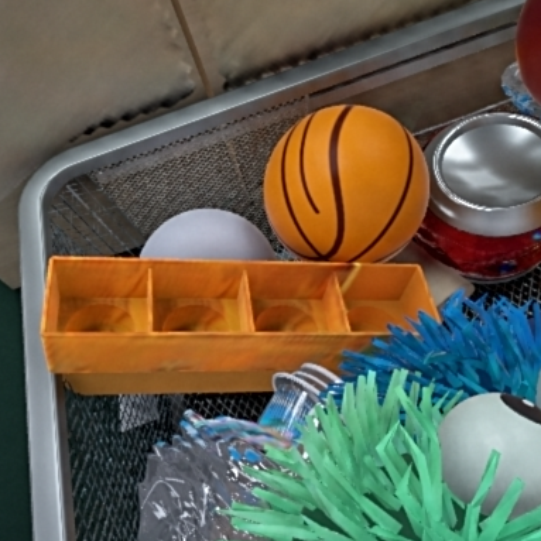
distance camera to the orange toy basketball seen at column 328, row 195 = 19.6 centimeters
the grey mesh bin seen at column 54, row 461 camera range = 17.1 centimeters
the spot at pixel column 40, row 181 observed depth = 23.0 centimeters
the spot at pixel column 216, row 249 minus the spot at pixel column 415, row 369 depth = 4.5 centimeters
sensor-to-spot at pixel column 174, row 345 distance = 17.9 centimeters
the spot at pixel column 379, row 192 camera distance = 19.5 centimeters
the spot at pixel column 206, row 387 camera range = 20.4 centimeters
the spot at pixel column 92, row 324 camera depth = 20.7 centimeters
